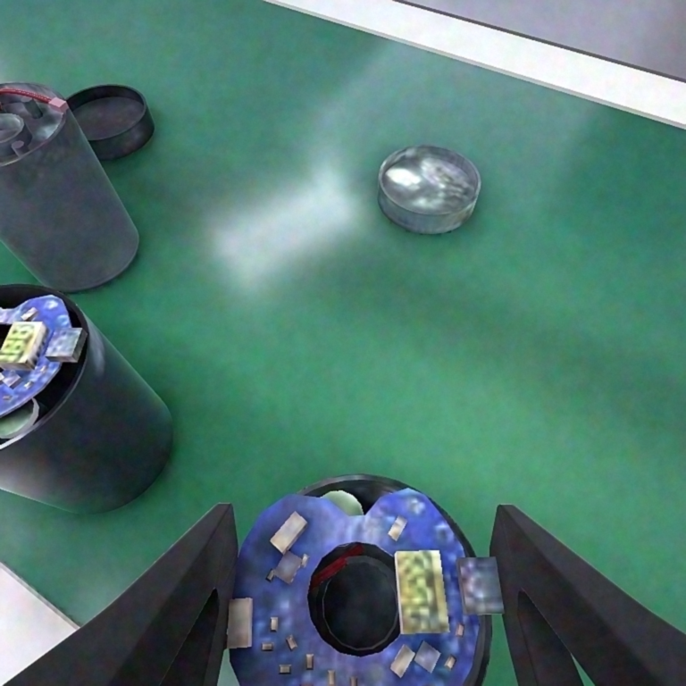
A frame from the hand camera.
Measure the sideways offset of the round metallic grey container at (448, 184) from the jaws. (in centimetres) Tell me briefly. 5.9 cm right.
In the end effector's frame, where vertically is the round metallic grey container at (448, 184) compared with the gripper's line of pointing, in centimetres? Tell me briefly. Target offset 4.2 cm up.
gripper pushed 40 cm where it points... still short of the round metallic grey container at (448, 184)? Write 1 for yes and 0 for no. 0
